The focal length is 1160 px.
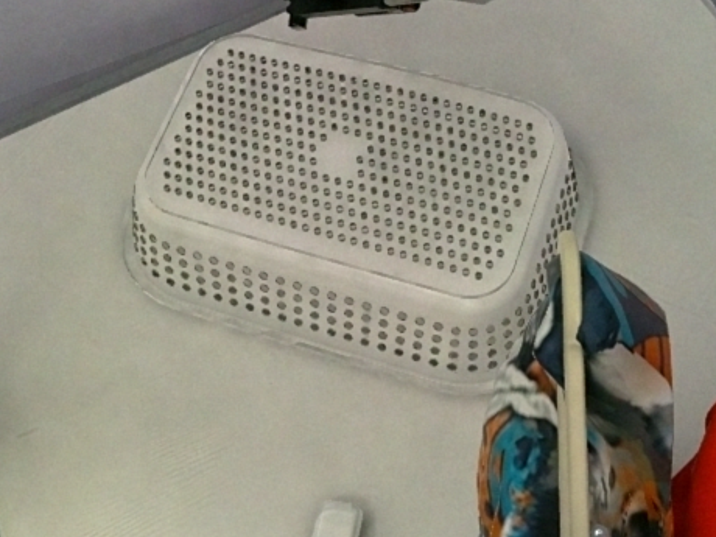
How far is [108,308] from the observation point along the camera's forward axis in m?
0.947

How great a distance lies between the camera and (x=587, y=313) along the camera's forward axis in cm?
38.3

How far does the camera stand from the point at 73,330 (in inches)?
37.07

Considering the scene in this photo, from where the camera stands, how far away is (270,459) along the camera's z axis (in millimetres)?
864

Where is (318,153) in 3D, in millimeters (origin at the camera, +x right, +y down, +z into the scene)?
(-30, -87, 888)

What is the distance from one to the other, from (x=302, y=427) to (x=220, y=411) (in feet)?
0.218

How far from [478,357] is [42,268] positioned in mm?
379

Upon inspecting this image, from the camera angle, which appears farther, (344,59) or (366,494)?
(344,59)

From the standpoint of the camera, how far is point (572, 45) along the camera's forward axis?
100.8 centimetres

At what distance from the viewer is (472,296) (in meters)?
0.813

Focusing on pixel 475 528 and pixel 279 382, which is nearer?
pixel 475 528

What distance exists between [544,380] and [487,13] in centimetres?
63.5

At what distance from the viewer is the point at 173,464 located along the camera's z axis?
2.866 feet

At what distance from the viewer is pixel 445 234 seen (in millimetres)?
842

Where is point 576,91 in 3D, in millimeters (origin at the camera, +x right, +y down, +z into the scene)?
(185, -150, 985)

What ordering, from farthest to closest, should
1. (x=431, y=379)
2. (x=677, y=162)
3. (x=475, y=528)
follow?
(x=677, y=162) > (x=431, y=379) > (x=475, y=528)

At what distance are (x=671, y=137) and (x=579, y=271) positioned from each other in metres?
0.597
